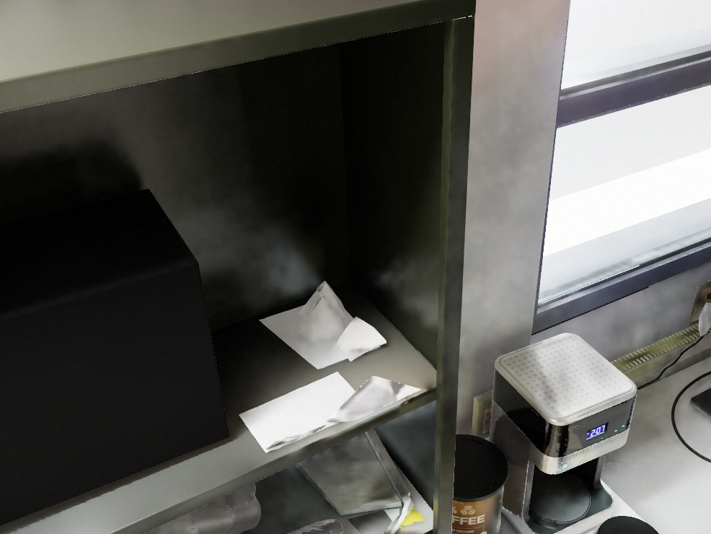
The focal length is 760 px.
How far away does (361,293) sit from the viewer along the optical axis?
4.114 feet

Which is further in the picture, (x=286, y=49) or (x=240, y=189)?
(x=240, y=189)

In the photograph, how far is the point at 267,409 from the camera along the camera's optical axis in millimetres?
1045

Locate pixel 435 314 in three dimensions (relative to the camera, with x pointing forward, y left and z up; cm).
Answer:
(104.5, -11.1, -6.6)

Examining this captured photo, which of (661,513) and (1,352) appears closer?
(1,352)

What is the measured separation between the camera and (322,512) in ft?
4.147

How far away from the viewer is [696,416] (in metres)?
2.010

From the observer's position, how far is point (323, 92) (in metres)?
1.085

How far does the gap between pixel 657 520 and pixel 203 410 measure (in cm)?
125.2

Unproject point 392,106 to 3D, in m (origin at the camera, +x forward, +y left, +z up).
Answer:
(0.978, -0.048, 0.207)

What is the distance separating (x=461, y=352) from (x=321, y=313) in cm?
46.9

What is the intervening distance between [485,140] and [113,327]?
71.9cm

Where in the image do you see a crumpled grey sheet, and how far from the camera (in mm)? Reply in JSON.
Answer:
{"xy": [316, 329], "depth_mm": 1155}

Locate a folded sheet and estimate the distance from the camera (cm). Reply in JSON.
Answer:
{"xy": [270, 418], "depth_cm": 102.9}

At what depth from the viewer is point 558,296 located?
1.774 meters

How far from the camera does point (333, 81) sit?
1.085m

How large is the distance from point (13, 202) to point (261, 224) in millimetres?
345

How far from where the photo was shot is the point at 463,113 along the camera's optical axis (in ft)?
2.703

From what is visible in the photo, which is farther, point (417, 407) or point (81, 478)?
point (417, 407)
